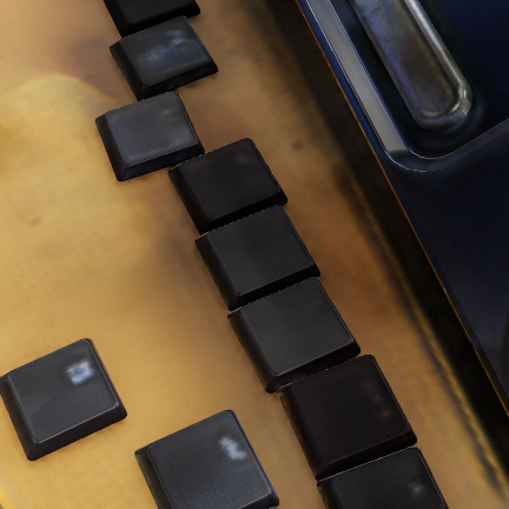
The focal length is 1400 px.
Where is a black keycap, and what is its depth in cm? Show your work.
Position in the image: (72, 405)
Edges: (11, 420), (109, 375)
Size in the image = sqrt((109 - 11)^2 + (420 - 375)^2) = 108 px
True size ≈ 1.8 cm
Depth = focal length * true size / size in the image = 1400 * 1.8 / 108 = 23.3 cm
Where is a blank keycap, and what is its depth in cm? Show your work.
Position in the image: (286, 344)
Edges: (246, 354), (339, 313)
Size in the image = sqrt((339 - 246)^2 + (354 - 313)^2) = 102 px
True size ≈ 1.7 cm
Depth = focal length * true size / size in the image = 1400 * 1.7 / 102 = 23.3 cm
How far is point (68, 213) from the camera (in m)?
0.264
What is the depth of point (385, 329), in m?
0.241
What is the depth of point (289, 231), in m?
0.253
